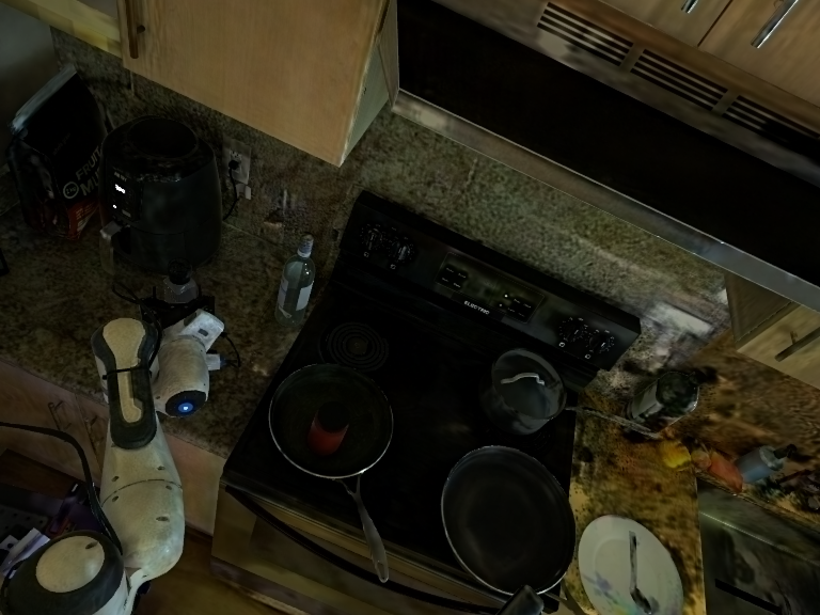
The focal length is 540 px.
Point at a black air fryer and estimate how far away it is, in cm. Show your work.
Pixel: (141, 188)
Edges: (136, 228), (201, 137)
Size in pixels = √((201 − 136)² + (228 − 137)²) = 112 px
Physical size ≈ 25.6 cm
Depth = focal length × physical size / size in pixels = 540 × 25.6 / 112 = 123.4 cm
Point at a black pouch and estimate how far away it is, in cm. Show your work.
Pixel: (48, 174)
Edges: (44, 233), (64, 67)
Size in pixels = √((64 − 44)² + (233 − 67)²) = 167 px
Physical size ≈ 39.8 cm
Depth = focal length × physical size / size in pixels = 540 × 39.8 / 167 = 128.7 cm
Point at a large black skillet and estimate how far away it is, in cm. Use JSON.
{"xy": [527, 527], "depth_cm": 121.1}
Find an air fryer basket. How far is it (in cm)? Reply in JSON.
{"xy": [151, 251], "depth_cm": 129.2}
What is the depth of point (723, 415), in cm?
152.0
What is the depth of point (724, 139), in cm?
71.7
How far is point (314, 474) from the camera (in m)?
1.095
